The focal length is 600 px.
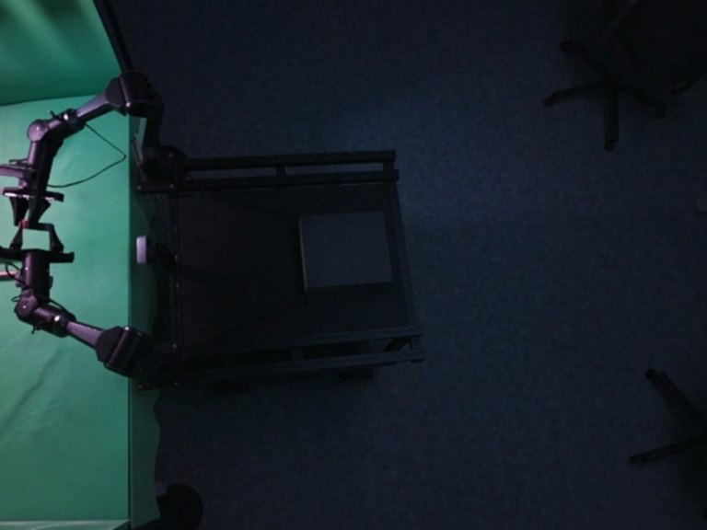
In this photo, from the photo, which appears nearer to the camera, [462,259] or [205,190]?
[205,190]

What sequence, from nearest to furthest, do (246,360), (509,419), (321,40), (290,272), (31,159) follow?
(31,159) → (290,272) → (246,360) → (509,419) → (321,40)

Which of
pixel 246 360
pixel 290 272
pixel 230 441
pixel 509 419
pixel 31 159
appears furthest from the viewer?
pixel 509 419

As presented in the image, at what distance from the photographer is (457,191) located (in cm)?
277.3

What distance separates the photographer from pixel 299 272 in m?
1.820

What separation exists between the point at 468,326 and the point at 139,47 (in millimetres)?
1984

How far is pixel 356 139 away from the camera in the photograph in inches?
109.81

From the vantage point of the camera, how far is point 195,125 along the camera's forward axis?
2703 millimetres

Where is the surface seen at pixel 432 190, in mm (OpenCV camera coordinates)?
(364, -343, 2758)

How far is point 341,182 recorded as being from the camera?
6.320 feet

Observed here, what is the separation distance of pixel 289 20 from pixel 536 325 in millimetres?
1879

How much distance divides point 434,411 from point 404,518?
16.73 inches

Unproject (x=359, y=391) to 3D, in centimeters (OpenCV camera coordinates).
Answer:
(2.4, 51.6, 243.1)

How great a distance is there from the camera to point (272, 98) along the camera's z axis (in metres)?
2.797

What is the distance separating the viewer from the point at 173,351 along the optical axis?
1659 mm

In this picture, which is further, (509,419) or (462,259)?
(462,259)

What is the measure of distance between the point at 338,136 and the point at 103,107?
1.483 meters

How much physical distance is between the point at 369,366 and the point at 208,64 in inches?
63.94

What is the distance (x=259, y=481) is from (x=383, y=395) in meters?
0.589

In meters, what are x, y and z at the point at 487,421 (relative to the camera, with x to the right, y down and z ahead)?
(0.553, 0.648, 2.461)

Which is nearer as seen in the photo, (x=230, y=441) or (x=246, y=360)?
(x=246, y=360)

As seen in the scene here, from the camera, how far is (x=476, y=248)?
2.696 metres

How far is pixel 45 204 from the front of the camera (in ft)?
4.738
